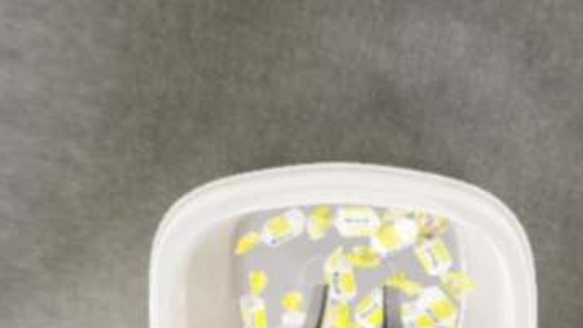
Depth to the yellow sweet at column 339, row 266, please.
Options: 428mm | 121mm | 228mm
228mm
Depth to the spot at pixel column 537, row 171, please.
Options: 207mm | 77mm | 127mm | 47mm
207mm
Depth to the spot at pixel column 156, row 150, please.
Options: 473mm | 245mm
245mm
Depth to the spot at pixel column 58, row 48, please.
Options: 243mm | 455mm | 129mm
243mm
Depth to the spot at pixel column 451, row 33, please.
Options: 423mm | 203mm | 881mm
203mm
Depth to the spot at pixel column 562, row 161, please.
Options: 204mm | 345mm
204mm
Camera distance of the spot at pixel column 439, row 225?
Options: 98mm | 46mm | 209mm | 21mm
209mm
